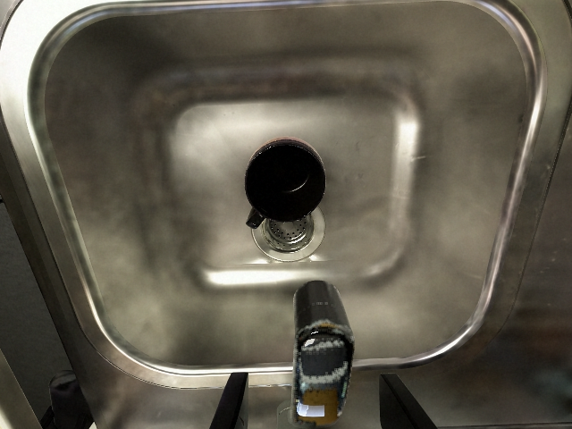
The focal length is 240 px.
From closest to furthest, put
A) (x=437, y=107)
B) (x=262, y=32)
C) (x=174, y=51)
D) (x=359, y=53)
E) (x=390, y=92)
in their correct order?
(x=262, y=32)
(x=174, y=51)
(x=359, y=53)
(x=437, y=107)
(x=390, y=92)

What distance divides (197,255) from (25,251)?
7.69 inches

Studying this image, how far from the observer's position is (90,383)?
28.6 cm

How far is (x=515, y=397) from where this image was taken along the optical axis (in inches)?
11.74

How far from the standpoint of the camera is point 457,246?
0.29 m

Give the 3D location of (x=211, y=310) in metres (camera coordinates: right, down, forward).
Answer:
(-0.112, 0.144, 0.363)

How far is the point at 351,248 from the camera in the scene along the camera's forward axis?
395 millimetres

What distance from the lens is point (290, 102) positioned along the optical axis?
326 millimetres

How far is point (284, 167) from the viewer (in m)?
0.35

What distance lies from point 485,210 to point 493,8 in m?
0.17

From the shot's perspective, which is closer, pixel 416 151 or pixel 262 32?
pixel 262 32

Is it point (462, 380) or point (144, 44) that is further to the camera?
point (462, 380)

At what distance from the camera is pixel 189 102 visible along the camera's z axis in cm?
32.4

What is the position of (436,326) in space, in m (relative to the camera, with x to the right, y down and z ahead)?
(0.182, 0.135, 0.293)

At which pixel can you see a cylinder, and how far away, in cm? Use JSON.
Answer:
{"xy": [329, 318], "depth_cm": 9.2}

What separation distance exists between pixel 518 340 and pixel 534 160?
20.4cm

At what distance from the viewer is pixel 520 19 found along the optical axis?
176 millimetres

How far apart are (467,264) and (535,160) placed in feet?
0.40
